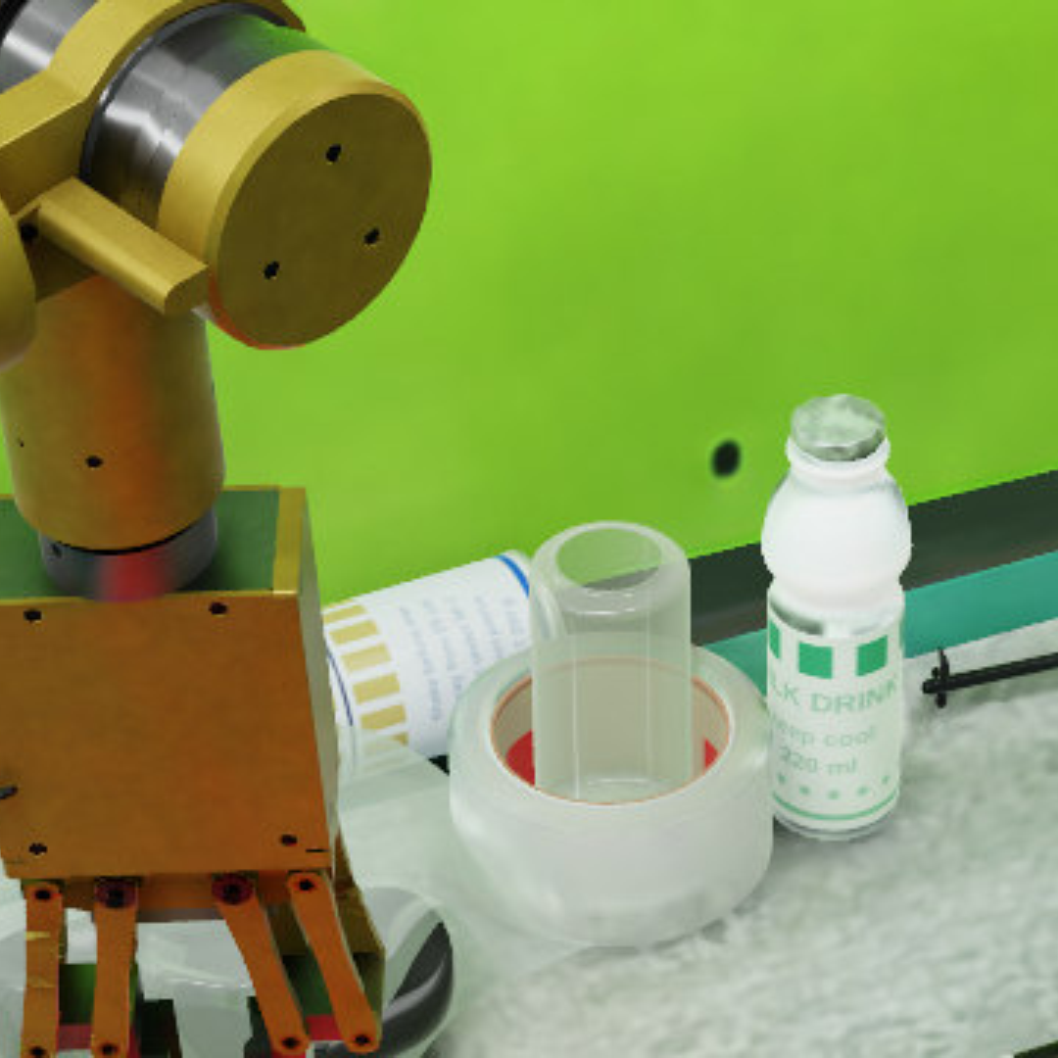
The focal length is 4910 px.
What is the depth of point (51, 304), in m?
1.096
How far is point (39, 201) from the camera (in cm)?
102.5
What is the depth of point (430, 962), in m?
1.531
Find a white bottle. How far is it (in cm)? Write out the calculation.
Location: (839, 680)
Edges: (767, 639), (902, 639)
Size in the image = 902 - 767 = 135 px
Actual size: about 4.4 cm
Depth = focal length * actual size / size in the image = 4910 * 4.4 / 135 = 160.0 cm
